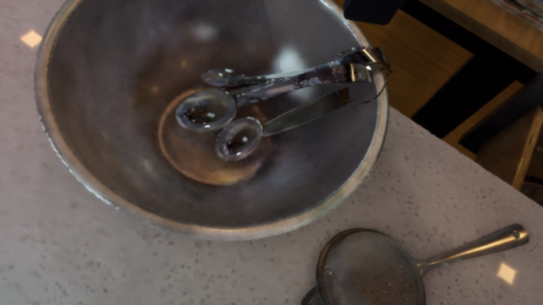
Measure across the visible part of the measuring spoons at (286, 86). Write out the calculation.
Actual size ≈ 14.0 cm
Edge pixels: (190, 130), (376, 47)
Size in the image = √((376 − 190)² + (130 − 47)²) = 204 px
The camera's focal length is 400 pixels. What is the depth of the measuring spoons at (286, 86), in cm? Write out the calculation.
Depth = focal length × actual size ÷ size in the image = 400 × 14.0 ÷ 204 = 27.5 cm
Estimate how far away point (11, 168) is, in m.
0.256
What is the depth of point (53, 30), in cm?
21.7
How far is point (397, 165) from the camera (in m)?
0.318
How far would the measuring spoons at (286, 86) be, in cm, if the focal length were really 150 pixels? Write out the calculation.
Depth = focal length × actual size ÷ size in the image = 150 × 14.0 ÷ 204 = 10.3 cm
